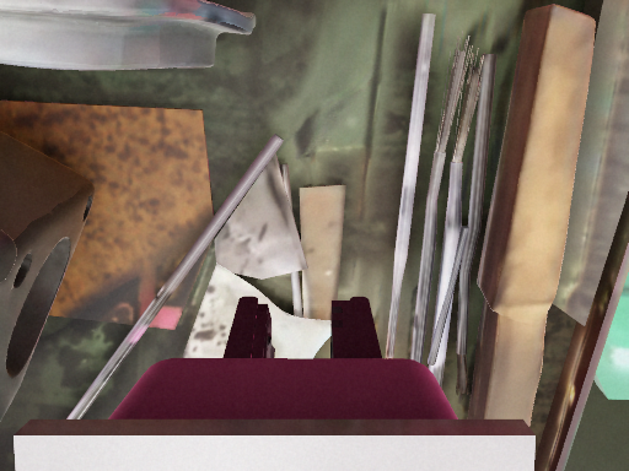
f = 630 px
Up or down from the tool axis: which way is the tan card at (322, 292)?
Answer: down
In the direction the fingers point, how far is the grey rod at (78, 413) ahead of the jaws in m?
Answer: 0.094
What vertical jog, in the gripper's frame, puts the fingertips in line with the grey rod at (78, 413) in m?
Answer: down by 0.124
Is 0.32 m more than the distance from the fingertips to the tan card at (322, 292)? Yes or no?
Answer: yes
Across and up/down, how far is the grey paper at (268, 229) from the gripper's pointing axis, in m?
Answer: left by 0.016, down by 0.046
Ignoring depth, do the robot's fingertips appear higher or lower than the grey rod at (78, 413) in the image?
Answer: higher
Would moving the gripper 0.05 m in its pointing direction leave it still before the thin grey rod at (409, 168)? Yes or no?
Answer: yes
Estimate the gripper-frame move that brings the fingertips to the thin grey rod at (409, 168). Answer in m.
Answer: right by 0.039, down by 0.021, forward by 0.121
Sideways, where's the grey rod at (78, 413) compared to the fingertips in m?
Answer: left by 0.100
